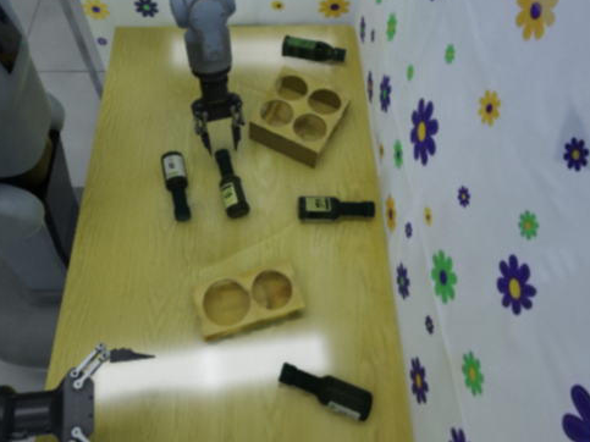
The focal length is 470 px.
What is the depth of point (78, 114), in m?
1.987
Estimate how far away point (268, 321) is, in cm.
82.1
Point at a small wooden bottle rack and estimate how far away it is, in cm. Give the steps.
Pixel: (244, 296)
Edges: (197, 314), (297, 284)
Size in the image = sqrt((297 - 197)^2 + (314 - 284)^2) = 104 px
Physical size ≈ 17.7 cm
Distance from the camera = focal length * physical size / size in the image = 470 * 17.7 / 104 = 80.0 cm
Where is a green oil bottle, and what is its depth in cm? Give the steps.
Pixel: (309, 49)
Edges: (282, 45), (332, 53)
Size in the image = sqrt((332 - 282)^2 + (53 - 45)^2) = 51 px
Physical size ≈ 11.9 cm
Distance from the camera = focal length * physical size / size in the image = 470 * 11.9 / 51 = 109.7 cm
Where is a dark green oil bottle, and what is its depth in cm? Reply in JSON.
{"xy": [240, 200], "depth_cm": 89.0}
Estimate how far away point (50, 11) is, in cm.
230.2
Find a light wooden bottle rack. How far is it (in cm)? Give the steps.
Pixel: (296, 106)
Edges: (280, 153), (316, 78)
Size in the image = sqrt((316 - 280)^2 + (153 - 78)^2) = 83 px
Physical size ≈ 18.4 cm
Distance from the camera = focal length * physical size / size in the image = 470 * 18.4 / 83 = 104.2 cm
